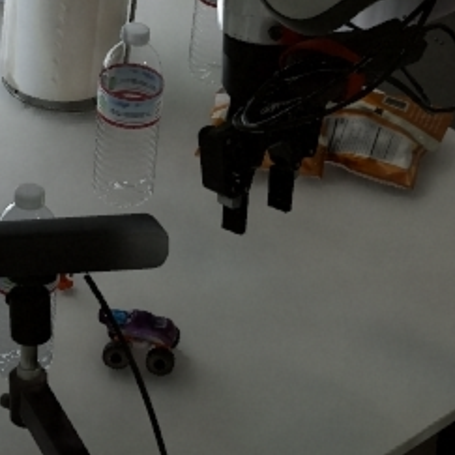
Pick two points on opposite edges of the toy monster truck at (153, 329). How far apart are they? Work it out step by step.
True size ~ 4.3 cm
Endpoints: (132, 346), (169, 318)
Apparent size = sqrt((169 - 132)**2 + (346 - 318)**2) = 46 px
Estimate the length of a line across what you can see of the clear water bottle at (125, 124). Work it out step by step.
True size ~ 6.1 cm
Endpoints: (97, 122), (158, 127)
Apparent size = sqrt((158 - 97)**2 + (127 - 122)**2) = 61 px
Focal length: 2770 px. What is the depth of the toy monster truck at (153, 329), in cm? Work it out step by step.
Distance = focal length * true size / apparent size = 2770 * 4.3 / 46 = 258.9 cm
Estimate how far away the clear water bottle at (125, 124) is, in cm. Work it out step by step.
Distance = focal length * true size / apparent size = 2770 * 6.1 / 61 = 277.0 cm
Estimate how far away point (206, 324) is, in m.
2.637
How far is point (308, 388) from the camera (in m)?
2.568
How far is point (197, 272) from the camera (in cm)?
270.7
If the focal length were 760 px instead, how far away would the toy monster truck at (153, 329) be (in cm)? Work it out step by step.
Distance = focal length * true size / apparent size = 760 * 4.3 / 46 = 71.0 cm
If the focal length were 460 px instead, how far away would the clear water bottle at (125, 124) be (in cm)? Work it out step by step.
Distance = focal length * true size / apparent size = 460 * 6.1 / 61 = 46.0 cm
